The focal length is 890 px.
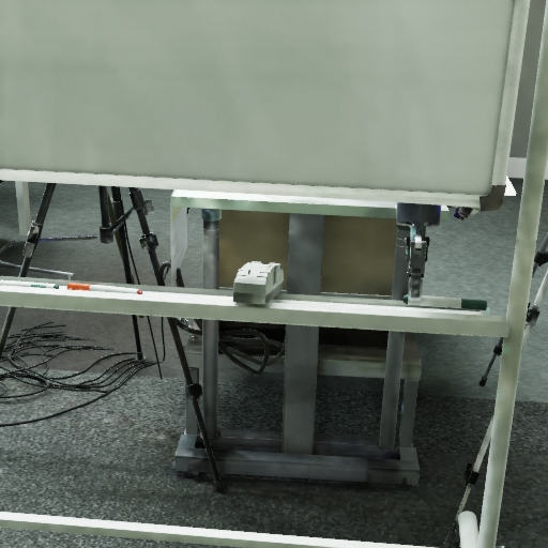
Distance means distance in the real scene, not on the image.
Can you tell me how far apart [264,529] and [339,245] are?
675 mm

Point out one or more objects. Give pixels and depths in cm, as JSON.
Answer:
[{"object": "grey whiteboard eraser", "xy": [246, 285], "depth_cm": 146.6}]

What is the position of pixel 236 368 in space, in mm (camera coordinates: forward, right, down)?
(2199, -94, 234)

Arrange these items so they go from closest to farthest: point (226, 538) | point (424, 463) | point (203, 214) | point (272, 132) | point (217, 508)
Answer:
1. point (272, 132)
2. point (226, 538)
3. point (203, 214)
4. point (217, 508)
5. point (424, 463)

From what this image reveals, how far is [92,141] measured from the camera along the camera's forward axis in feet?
4.660

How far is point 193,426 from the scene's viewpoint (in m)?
2.262

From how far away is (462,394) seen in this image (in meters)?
2.605

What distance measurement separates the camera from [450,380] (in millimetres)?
2682

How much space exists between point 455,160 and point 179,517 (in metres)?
1.114

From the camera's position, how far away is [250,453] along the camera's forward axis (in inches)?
86.56

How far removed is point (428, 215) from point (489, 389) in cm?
131.8

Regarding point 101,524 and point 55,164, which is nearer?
point 55,164

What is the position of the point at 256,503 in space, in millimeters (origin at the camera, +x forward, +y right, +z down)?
(2100, -42, 542)

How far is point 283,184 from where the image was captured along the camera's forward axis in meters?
1.413

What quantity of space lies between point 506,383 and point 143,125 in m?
0.727

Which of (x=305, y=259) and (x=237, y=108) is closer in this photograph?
(x=237, y=108)

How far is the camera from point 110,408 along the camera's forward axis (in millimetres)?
2487

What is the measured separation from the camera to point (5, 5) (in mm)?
1345
